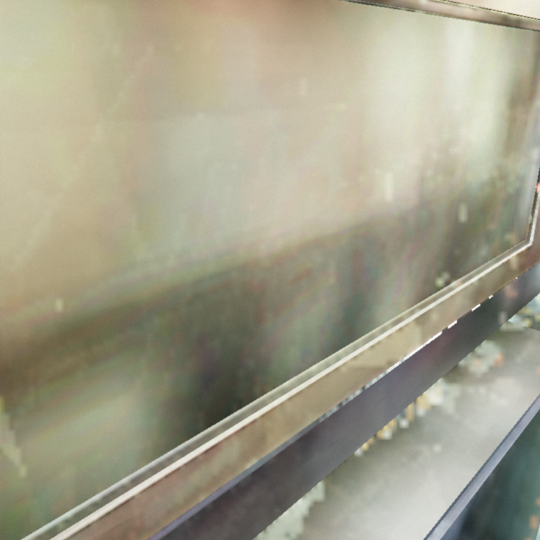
point (528, 184) camera distance (inches) = 28
point (446, 410) camera distance (inches) = 28
point (83, 15) camera distance (inches) = 9
point (171, 375) camera distance (inches) = 13
point (474, 384) camera distance (inches) = 30
point (222, 331) camera distance (inches) = 13
point (114, 233) depth value (inches) = 10
